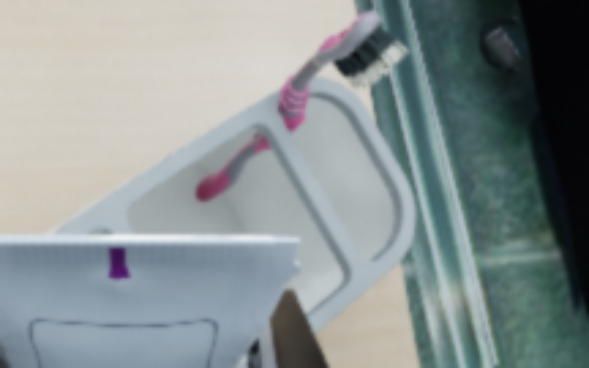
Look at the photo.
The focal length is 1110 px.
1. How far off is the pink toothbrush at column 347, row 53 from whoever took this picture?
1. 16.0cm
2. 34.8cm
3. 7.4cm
2
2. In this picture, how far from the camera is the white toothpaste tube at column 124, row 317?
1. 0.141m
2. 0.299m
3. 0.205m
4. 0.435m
1
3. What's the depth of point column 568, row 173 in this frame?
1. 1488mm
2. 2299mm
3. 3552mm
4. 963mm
1
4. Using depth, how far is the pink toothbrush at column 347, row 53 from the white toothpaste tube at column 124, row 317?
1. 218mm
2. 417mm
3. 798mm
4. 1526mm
1
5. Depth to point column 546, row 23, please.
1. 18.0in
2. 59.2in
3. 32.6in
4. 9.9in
2
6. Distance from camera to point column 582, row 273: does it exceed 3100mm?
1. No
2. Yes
1
